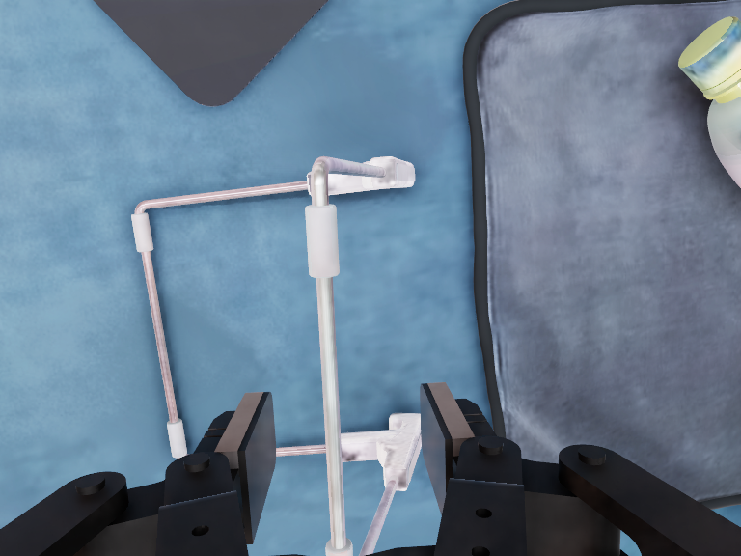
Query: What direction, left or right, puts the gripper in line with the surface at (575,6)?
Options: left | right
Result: right
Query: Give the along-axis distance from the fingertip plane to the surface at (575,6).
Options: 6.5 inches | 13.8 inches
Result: 6.5 inches
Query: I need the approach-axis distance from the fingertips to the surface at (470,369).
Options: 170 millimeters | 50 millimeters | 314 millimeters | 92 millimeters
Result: 170 millimeters
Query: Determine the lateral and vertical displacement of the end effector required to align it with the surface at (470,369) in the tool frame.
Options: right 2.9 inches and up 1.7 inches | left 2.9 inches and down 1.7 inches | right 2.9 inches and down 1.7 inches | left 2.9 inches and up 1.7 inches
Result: right 2.9 inches and down 1.7 inches
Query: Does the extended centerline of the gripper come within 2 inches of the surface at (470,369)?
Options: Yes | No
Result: No
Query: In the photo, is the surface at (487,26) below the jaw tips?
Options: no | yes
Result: no
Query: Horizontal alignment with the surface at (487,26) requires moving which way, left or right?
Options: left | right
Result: right
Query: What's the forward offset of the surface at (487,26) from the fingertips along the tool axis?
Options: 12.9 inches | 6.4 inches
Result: 6.4 inches
